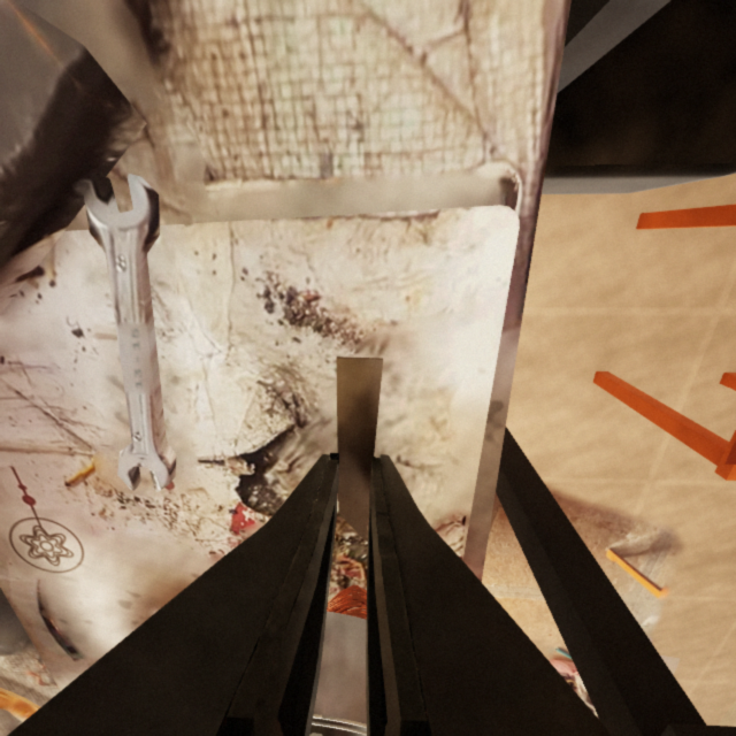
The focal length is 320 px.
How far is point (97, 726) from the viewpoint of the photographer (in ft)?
0.09

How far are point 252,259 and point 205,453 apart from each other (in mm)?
79

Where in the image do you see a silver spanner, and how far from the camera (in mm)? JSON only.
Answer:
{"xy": [136, 344], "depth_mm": 108}

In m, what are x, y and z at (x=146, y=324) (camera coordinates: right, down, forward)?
(-0.072, -0.014, 0.105)

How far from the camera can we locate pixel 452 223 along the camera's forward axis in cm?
9.4

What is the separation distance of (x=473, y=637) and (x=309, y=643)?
0.05 meters

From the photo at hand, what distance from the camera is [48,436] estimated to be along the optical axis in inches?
5.02

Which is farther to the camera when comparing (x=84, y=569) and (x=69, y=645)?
(x=69, y=645)

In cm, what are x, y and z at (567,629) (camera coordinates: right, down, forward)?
(21.9, 28.7, 35.3)

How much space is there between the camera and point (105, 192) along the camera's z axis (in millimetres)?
91

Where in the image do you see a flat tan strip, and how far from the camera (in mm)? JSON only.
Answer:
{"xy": [352, 370], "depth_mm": 83}

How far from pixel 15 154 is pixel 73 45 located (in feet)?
0.10

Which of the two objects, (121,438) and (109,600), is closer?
(121,438)

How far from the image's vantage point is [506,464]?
0.56 metres

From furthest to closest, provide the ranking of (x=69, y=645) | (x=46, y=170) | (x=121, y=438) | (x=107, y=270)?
(x=69, y=645) > (x=121, y=438) > (x=107, y=270) > (x=46, y=170)

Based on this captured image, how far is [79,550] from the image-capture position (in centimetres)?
15.1

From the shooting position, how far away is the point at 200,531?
14.4 cm

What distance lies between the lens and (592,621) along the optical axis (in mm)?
327

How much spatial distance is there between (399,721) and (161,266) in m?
0.12
